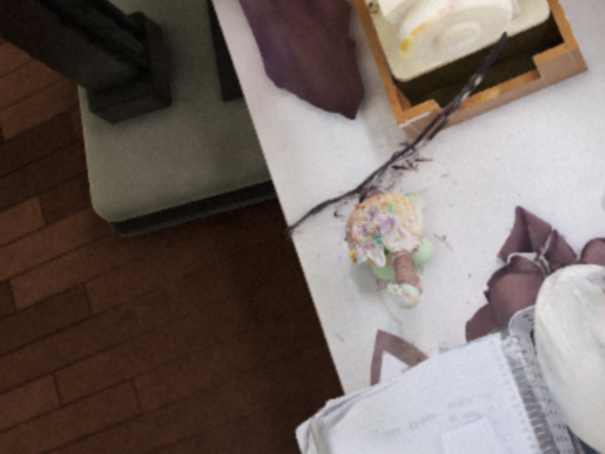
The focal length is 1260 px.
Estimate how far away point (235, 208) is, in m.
2.311
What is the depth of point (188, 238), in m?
2.338
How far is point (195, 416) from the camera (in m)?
2.246
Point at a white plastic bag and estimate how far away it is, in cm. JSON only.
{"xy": [569, 313], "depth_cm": 115.3}
